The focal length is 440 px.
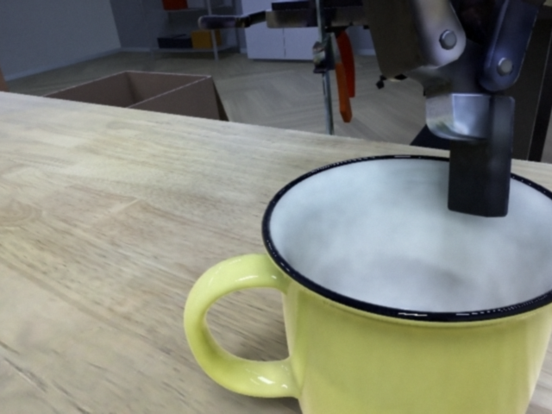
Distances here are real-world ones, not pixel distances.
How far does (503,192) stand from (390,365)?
62mm

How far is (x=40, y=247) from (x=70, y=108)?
0.417m

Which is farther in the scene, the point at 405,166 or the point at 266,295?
the point at 266,295

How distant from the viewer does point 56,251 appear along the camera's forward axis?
305 mm

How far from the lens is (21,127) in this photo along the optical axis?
59.4 cm

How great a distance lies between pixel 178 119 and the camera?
1.821ft

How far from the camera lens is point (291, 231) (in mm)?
159

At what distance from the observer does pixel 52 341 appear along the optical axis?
0.228 m

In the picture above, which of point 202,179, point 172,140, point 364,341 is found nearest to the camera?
point 364,341

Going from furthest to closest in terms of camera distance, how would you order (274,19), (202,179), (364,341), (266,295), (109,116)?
1. (274,19)
2. (109,116)
3. (202,179)
4. (266,295)
5. (364,341)

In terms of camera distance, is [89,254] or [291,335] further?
[89,254]

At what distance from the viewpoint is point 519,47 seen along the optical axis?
0.414 feet

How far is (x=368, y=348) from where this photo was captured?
117mm

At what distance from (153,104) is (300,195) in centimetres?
143.8

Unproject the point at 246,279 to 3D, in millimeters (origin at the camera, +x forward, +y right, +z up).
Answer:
(139, -9, -23)

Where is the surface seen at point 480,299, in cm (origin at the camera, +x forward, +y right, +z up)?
(18.1, 8.3, -3.8)

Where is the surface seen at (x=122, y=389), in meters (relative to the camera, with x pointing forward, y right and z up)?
(0.197, -0.070, -0.082)

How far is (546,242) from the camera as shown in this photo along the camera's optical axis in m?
0.138

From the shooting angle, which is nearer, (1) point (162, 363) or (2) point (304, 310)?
(2) point (304, 310)

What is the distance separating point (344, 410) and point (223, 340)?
95mm

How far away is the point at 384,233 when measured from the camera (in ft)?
0.630

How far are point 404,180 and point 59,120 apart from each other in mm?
565

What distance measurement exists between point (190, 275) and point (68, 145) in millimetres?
326
